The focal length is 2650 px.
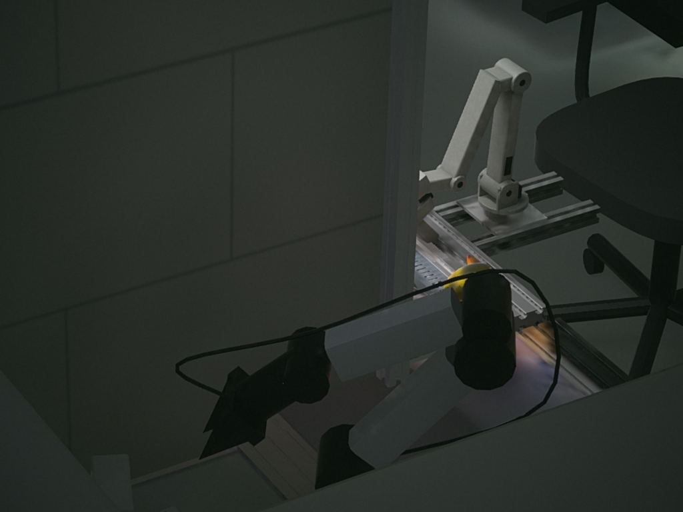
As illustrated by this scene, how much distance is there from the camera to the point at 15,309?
3462mm

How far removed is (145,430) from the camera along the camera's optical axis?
3.688 m

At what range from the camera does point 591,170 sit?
4.958 m

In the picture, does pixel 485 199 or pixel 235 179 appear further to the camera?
pixel 485 199

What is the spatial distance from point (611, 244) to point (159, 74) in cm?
222.5

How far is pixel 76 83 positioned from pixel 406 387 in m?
0.578

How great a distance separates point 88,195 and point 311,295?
43.5 centimetres

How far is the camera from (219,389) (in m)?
3.725

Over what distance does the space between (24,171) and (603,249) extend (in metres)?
2.286

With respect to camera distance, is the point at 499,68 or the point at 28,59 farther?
the point at 499,68

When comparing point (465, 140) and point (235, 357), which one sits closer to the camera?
point (235, 357)

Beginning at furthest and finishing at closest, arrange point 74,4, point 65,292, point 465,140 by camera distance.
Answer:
point 465,140
point 65,292
point 74,4

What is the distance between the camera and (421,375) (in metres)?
3.409

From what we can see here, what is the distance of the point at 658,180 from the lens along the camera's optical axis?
4934 mm

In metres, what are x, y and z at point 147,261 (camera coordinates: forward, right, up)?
(3.543, -0.260, -0.008)

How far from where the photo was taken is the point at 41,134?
3349 mm

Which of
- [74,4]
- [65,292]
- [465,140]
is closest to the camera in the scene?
[74,4]

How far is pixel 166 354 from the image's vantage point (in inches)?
143.35

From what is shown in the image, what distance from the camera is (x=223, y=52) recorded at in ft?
11.286

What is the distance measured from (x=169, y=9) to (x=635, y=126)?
1.914 metres

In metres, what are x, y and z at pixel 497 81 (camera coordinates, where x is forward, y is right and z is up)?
(4.100, 0.241, 0.271)

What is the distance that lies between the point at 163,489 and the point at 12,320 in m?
0.347

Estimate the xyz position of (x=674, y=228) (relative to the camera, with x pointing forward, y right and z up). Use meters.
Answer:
(4.830, 0.608, 0.051)
